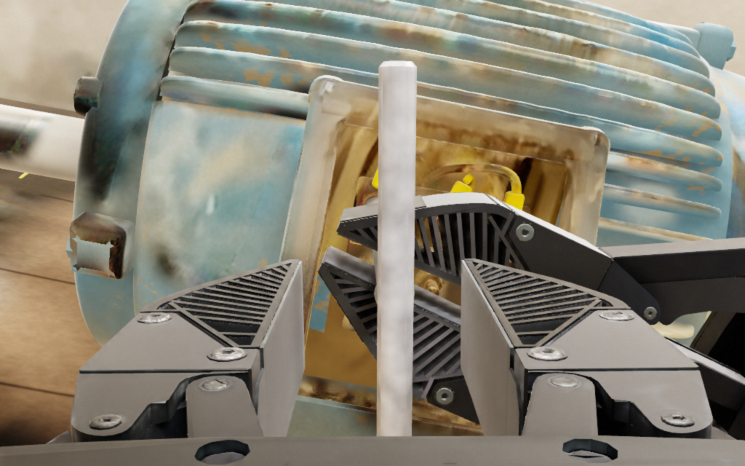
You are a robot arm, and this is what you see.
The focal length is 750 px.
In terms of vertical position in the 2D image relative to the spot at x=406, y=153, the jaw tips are further down.
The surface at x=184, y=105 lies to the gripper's left.
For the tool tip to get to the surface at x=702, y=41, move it 19.7 centimetres to the right, 8.6 centimetres up and 29.5 centimetres forward.
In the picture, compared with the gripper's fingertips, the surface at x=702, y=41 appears higher.
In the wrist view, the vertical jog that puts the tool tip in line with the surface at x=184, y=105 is 4.8 centimetres up.
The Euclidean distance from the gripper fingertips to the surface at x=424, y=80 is 23.1 centimetres.
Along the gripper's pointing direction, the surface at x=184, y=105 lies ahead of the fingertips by 19.3 centimetres.
